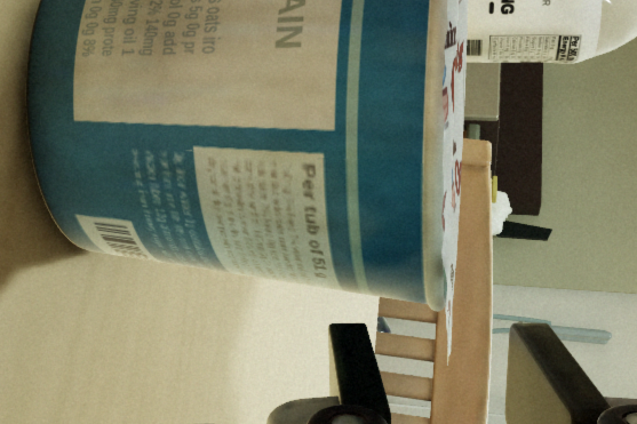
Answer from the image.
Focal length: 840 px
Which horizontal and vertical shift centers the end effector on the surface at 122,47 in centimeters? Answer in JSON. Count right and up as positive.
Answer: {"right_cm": -6.0, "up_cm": 6.2}
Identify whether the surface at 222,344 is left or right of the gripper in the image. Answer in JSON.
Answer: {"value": "left"}
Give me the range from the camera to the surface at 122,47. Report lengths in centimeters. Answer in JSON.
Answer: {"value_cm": 15.9}
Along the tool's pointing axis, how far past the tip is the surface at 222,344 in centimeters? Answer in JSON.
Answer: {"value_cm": 13.0}
